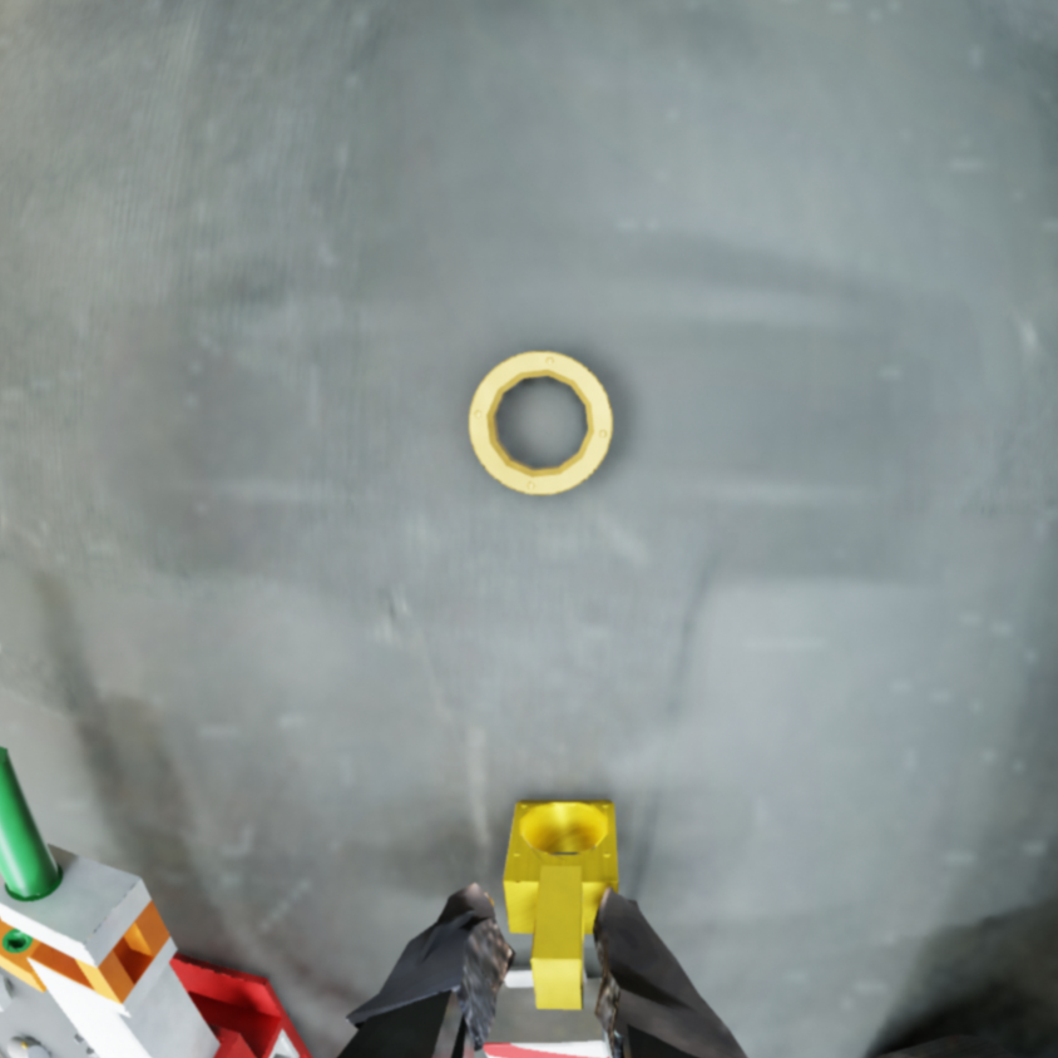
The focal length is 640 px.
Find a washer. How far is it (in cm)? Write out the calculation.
Position in the image: (488, 391)
Endpoints: (540, 350), (540, 495)
Size in pixels = 495 - 350 = 145 px
Real size: about 2.5 cm
Depth = focal length * real size / size in pixels = 640 * 2.5 / 145 = 11.0 cm
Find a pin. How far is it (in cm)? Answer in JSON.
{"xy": [14, 825], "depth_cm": 8.2}
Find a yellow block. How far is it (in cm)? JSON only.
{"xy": [554, 885], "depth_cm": 9.7}
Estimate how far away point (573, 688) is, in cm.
12.2
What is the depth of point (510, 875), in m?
0.100
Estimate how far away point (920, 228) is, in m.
0.110
